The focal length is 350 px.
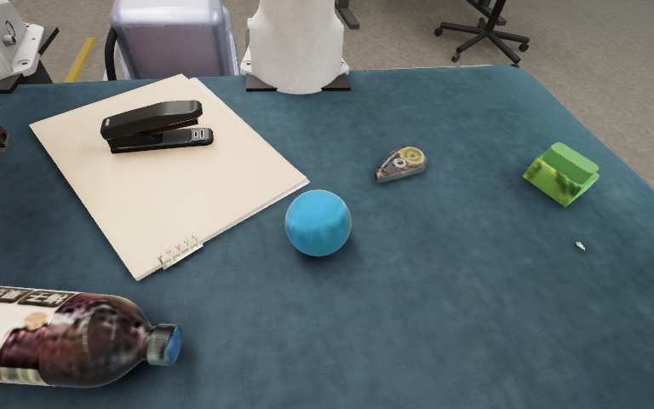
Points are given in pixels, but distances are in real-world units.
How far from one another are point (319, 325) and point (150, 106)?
32.1cm

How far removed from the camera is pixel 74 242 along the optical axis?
1.156ft

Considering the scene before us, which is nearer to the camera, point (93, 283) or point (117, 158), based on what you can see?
point (93, 283)

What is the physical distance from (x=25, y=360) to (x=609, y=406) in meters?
0.453

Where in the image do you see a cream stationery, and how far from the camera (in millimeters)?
[121, 195], 386 millimeters

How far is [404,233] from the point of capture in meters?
0.396

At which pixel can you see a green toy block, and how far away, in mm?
(548, 174), 444 mm

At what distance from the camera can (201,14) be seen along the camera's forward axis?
2.179 ft

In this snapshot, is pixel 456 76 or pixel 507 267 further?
pixel 456 76

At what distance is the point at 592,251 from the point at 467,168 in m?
0.173

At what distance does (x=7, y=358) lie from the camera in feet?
0.753

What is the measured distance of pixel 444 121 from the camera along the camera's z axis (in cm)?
54.5

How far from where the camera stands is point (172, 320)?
0.310 meters

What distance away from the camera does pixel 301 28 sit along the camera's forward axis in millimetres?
493

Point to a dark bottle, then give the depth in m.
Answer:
(70, 347), 0.232 m

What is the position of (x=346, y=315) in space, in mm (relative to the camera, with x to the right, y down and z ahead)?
(18, 105, 328)

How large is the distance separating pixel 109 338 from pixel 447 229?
34.2 cm

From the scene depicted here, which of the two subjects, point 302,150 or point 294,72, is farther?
point 294,72

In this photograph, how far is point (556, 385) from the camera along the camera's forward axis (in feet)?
0.995

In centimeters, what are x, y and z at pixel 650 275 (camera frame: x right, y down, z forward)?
(36.3, 8.0, 38.8)

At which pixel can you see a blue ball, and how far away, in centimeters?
(306, 222), 32.0 centimeters
